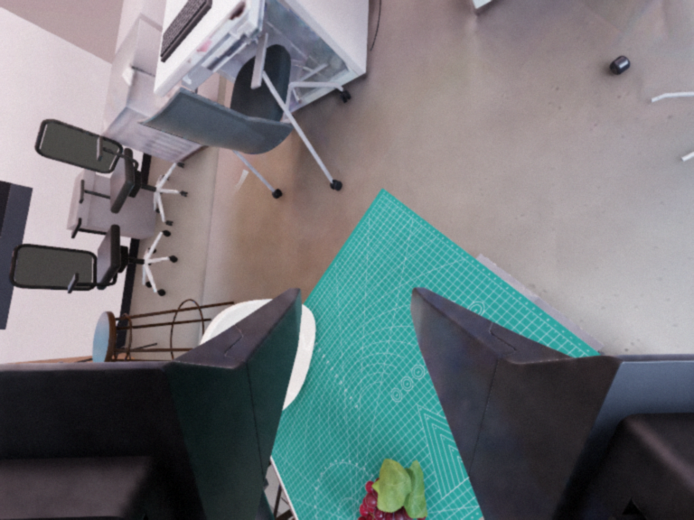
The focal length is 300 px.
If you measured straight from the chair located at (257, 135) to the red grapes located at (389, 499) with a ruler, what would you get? Close to 1.4 meters.
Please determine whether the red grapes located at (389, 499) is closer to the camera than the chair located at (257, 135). yep
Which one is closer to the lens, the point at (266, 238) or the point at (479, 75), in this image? The point at (479, 75), by the look of it.
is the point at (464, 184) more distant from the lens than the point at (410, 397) yep
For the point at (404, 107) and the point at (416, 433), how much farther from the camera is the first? Roughly 1.0 meters.
